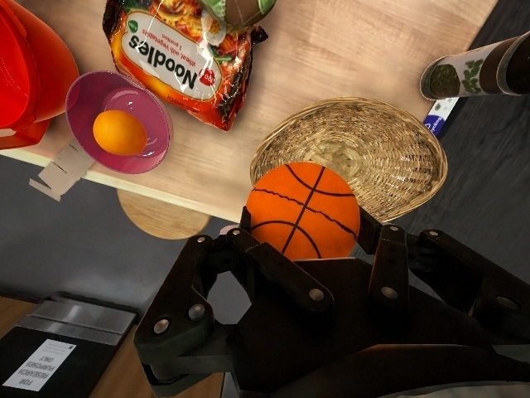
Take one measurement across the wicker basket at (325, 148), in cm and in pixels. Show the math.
Actual size ≈ 21.4 cm
Edges: (271, 130), (445, 179)
Apparent size = √((445 − 271)² + (179 − 130)²) = 181 px
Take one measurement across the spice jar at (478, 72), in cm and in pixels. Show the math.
Actual size ≈ 5.0 cm
Edges: (471, 49), (485, 95)
Apparent size = √((485 − 471)² + (95 − 49)²) = 48 px
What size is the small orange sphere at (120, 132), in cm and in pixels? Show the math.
Actual size ≈ 5.4 cm
Edges: (120, 110), (120, 155)
Apparent size = 155 − 110 = 45 px
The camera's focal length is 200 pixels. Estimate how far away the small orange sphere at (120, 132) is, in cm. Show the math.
Distance from the camera = focal length × actual size / apparent size = 200 × 5.4 / 45 = 24.0 cm
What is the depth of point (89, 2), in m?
0.230
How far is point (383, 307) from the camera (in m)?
0.063
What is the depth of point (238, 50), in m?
0.218
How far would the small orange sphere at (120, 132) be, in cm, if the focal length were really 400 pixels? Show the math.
Distance from the camera = focal length × actual size / apparent size = 400 × 5.4 / 45 = 48.0 cm
